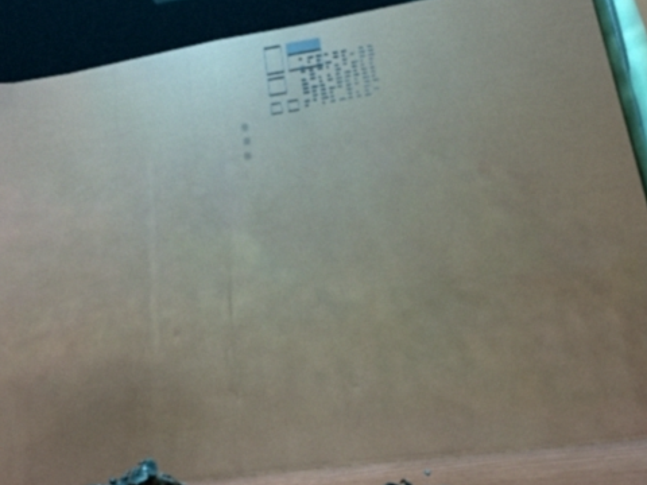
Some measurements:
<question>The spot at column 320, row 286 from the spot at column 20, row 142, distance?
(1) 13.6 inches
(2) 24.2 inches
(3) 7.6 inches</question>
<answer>(2)</answer>
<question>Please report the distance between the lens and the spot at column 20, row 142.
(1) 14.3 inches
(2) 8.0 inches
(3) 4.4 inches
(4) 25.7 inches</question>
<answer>(4)</answer>
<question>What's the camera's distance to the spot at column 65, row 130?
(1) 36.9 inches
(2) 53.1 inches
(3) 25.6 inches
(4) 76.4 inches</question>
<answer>(3)</answer>
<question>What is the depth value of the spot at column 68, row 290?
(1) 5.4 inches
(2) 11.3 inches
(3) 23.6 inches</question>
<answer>(3)</answer>
